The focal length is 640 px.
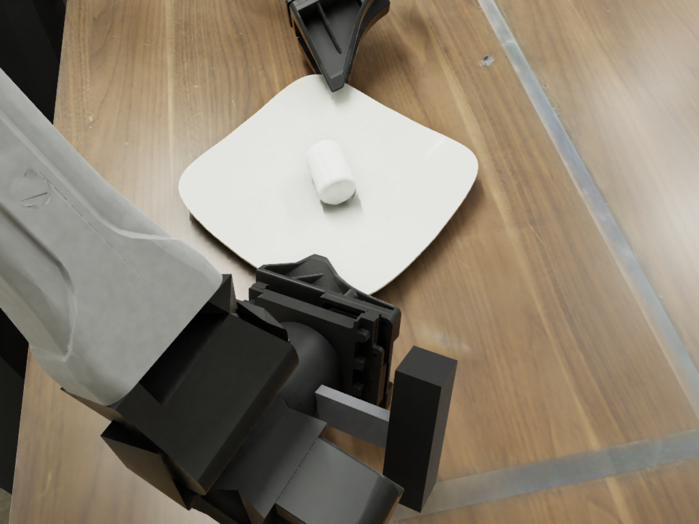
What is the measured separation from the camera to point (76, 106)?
0.624 meters

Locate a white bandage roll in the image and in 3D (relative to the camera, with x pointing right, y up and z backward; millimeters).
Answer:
[324, 168], at (-21, 78, -533)

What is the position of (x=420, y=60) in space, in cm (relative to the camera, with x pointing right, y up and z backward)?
(7.5, 21.2, -67.3)

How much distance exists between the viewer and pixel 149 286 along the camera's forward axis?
0.230 metres

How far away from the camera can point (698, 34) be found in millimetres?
706

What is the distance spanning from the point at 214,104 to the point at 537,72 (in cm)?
33.3

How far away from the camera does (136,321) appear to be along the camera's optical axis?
0.226m

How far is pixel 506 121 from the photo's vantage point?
2.045ft

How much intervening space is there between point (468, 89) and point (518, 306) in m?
0.253

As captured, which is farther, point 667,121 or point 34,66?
point 34,66

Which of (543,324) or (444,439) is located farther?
(543,324)

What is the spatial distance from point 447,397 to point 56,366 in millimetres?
193

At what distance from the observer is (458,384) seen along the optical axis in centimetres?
46.8

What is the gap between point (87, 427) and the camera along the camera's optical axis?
17.52 inches

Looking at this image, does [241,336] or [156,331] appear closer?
[156,331]

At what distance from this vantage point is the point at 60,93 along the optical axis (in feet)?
2.080

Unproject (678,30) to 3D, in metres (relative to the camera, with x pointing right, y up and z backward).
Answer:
(0.364, 0.257, -0.709)

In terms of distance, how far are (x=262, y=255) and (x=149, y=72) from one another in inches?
10.69
